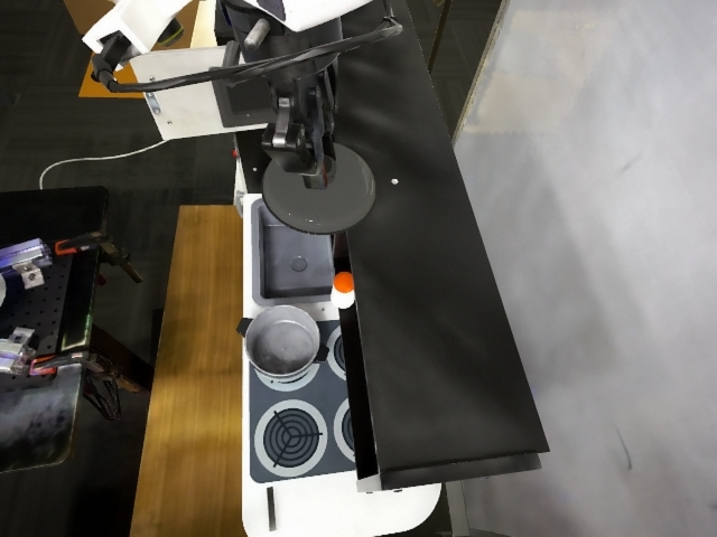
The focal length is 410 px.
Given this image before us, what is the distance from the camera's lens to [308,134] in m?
0.34

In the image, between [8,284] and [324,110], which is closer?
[324,110]

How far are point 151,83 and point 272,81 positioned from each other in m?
0.10

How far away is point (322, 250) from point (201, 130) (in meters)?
0.36

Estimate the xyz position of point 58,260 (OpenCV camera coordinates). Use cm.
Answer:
(-61.9, -1.7, 85.6)

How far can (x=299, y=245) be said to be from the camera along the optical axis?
0.93 metres

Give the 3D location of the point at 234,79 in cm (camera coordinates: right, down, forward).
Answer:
(-6.2, -9.4, 20.7)

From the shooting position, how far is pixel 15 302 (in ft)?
2.65

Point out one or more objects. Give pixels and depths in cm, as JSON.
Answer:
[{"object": "dark grey pot lid", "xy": [305, 208], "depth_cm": 39.8}]

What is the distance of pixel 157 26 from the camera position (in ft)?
0.83

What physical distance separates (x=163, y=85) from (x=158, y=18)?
81mm

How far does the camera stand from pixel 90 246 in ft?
2.93

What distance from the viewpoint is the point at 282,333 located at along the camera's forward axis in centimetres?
75.5

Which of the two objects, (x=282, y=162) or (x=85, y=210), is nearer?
(x=282, y=162)

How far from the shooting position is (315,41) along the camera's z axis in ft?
0.90

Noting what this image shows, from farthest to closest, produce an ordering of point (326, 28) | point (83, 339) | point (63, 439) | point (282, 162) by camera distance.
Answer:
point (83, 339) > point (63, 439) > point (282, 162) > point (326, 28)

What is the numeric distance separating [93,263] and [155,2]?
0.78 metres

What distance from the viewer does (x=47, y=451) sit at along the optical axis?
2.307 feet
